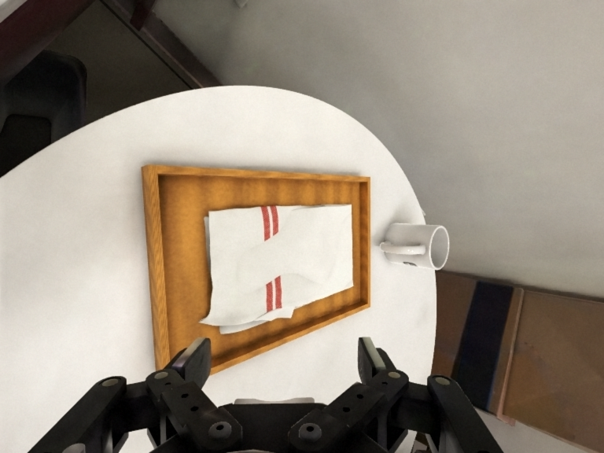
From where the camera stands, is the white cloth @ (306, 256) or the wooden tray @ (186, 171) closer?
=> wooden tray
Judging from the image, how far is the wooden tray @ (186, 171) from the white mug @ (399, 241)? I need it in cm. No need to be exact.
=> 41
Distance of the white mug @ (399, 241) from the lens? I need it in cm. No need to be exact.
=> 56
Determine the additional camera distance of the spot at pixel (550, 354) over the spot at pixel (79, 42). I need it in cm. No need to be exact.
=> 32
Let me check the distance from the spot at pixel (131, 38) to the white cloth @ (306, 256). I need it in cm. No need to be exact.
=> 97
